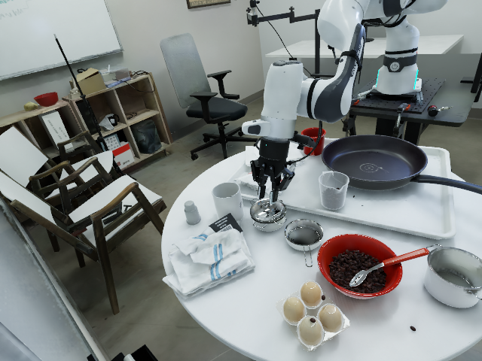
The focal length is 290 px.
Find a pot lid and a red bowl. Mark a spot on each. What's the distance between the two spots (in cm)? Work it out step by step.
Pot lid: pixel (265, 208), depth ≈ 78.7 cm
Red bowl: pixel (365, 247), depth ≈ 65.1 cm
Gap across the image ≈ 23.0 cm
Depth gap = 78.7 - 65.1 = 13.6 cm
Distance = √(gap across the image² + depth gap²) = √(23.0² + 13.6²) = 26.7 cm
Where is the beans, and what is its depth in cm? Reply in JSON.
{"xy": [337, 273], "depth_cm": 62.1}
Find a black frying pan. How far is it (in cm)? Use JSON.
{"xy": [376, 155], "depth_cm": 101.6}
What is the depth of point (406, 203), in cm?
79.2
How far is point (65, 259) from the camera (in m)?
1.91
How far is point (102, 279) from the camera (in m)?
1.71
